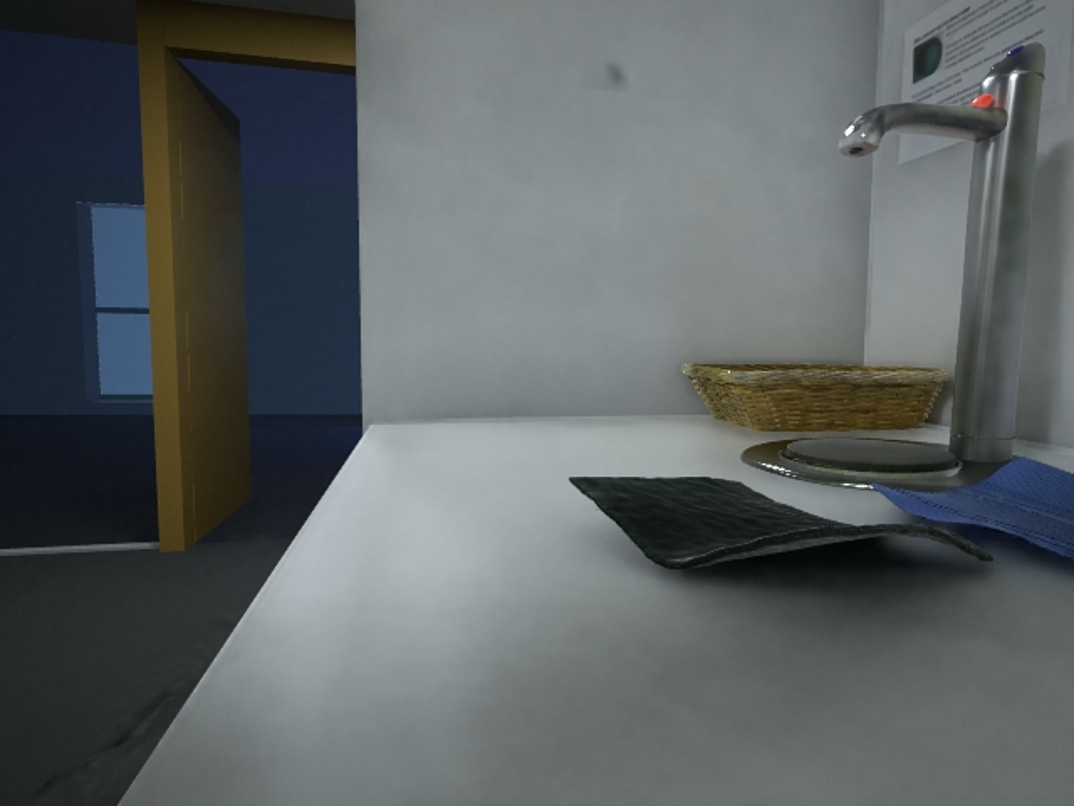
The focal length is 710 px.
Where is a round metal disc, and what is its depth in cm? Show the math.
Location: (903, 460)
Edge pixels: (787, 449), (954, 460)
Size in pixels = sqrt((954 - 787)**2 + (460 - 449)**2) = 167 px
Actual size ~ 11.3 cm
Depth = focal length * actual size / size in pixels = 710 * 11.3 / 167 = 48.0 cm
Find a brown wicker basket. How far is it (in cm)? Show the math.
Location: (888, 390)
Edge pixels: (701, 397), (934, 397)
Size in pixels = 934 - 701 = 233 px
Actual size ~ 23.7 cm
Depth = focal length * actual size / size in pixels = 710 * 23.7 / 233 = 72.2 cm
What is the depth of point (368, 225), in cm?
69.9
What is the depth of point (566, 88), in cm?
74.2
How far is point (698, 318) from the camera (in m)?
0.81
